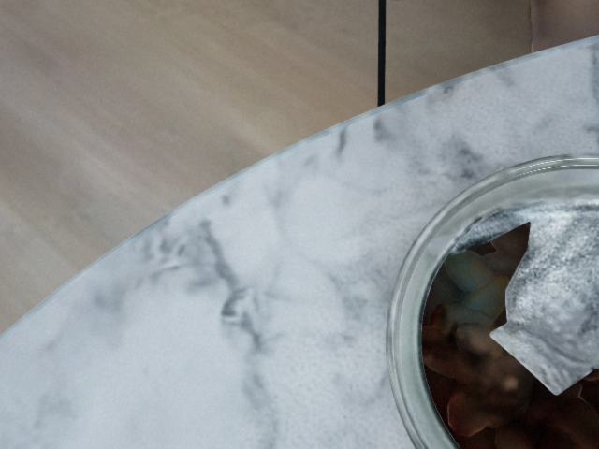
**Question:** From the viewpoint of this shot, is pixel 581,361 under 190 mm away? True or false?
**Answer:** true

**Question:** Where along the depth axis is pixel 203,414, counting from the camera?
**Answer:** 173 mm or so.

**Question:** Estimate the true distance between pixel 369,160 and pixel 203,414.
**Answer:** Around 113 mm.

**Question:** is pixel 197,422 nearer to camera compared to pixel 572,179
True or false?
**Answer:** false

